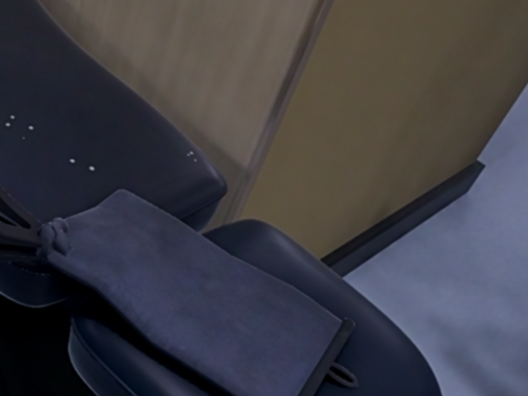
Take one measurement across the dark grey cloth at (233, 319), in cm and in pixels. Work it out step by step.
True size ≈ 19.5 cm
Endpoints: (82, 212), (321, 382)
Size in pixels = √((321 − 82)² + (382 − 212)²) = 293 px
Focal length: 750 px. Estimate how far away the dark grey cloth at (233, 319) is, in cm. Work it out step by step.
Distance from the camera = focal length × true size ÷ size in pixels = 750 × 19.5 ÷ 293 = 49.9 cm
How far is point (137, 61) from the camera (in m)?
0.84
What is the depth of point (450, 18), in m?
0.93
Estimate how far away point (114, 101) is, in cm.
67.7
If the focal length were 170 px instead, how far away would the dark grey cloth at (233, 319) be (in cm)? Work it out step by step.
Distance from the camera = focal length × true size ÷ size in pixels = 170 × 19.5 ÷ 293 = 11.3 cm
